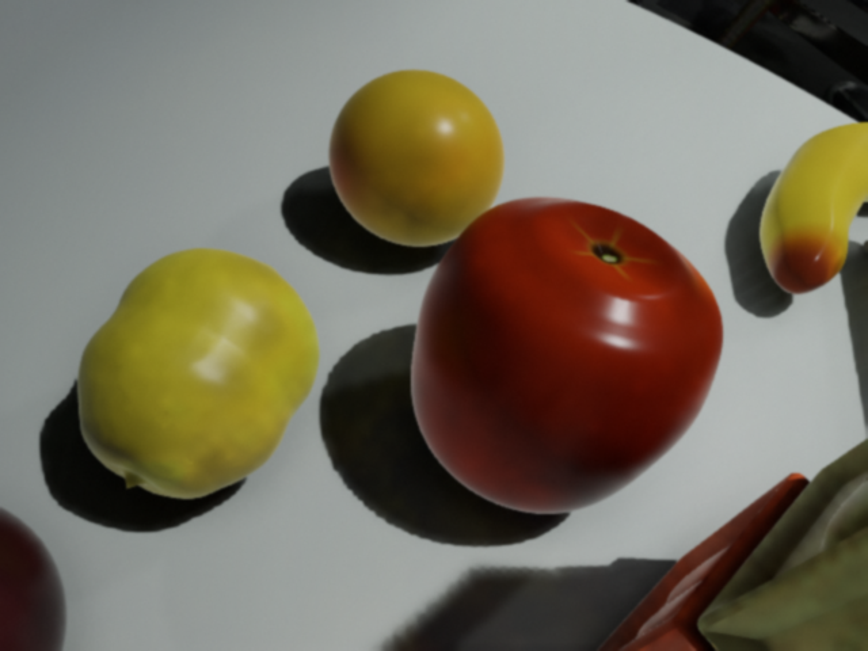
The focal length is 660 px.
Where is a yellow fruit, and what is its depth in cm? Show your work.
Pixel: (385, 136)
Edges: (350, 214), (480, 100)
Span in pixels = sqrt((480 - 350)^2 + (214 - 100)^2) = 173 px
True span: about 5.5 cm
Distance from the camera = focal length * true span / span in pixels = 660 * 5.5 / 173 = 21.0 cm
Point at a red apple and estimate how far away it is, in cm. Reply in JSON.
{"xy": [625, 324], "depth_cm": 13.2}
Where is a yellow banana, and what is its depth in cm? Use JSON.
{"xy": [821, 219], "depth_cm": 25.2}
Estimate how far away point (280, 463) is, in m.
0.17
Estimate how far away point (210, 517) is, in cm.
16.0
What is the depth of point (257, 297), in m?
0.14
